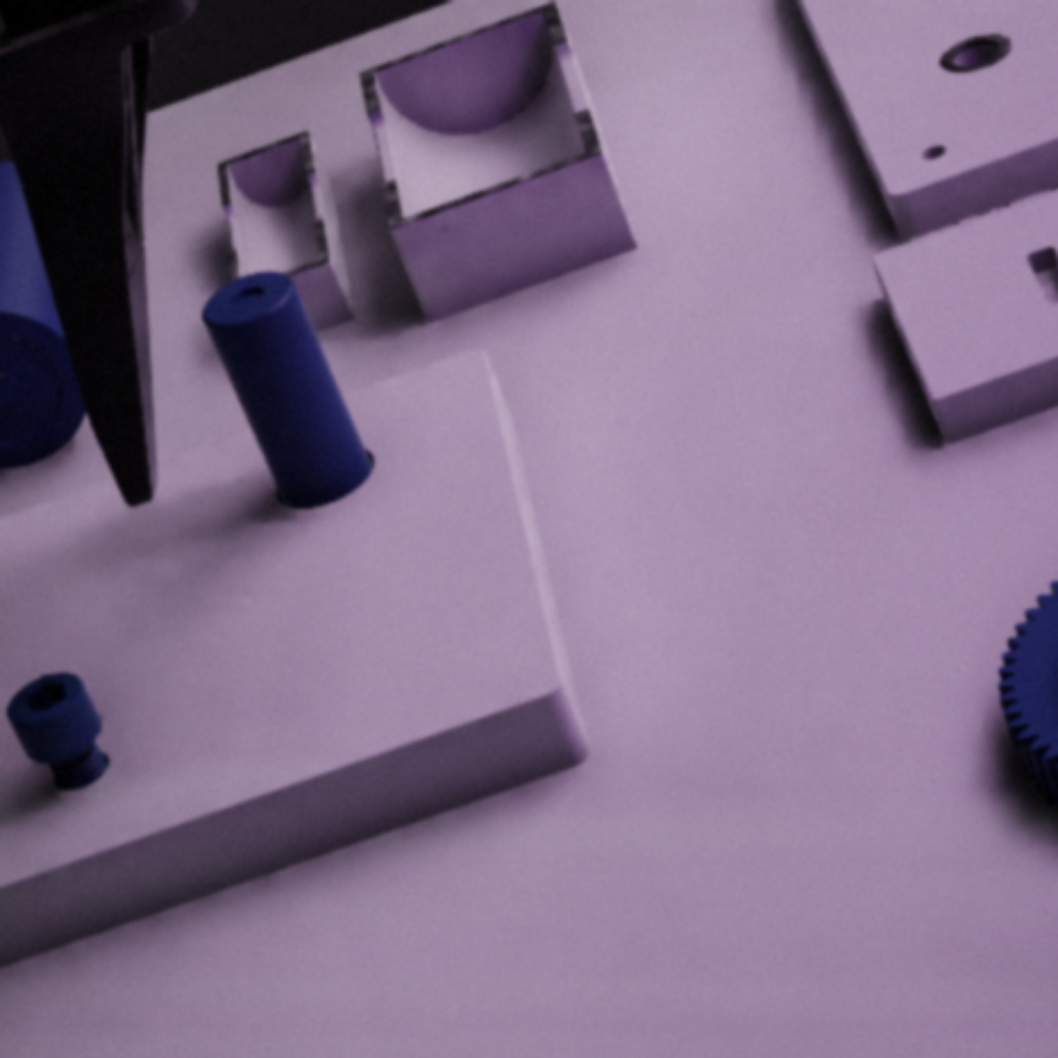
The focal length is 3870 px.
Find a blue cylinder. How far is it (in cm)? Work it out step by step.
Position in the image: (291, 409)
Endpoints: (238, 279), (336, 499)
Apparent size = √((336 - 238)² + (499 - 279)²) = 241 px
Actual size ≈ 3.9 cm
Depth = focal length · actual size / apparent size = 3870 · 3.9 / 241 = 62.6 cm
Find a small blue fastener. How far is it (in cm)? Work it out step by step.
Position in the image: (69, 745)
Endpoints: (35, 681), (87, 785)
Apparent size = √((87 - 35)² + (785 - 681)²) = 116 px
Actual size ≈ 1.7 cm
Depth = focal length · actual size / apparent size = 3870 · 1.7 / 116 = 56.7 cm
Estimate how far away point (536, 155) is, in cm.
72.3
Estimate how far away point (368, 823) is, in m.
0.57
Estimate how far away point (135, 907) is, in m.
0.57
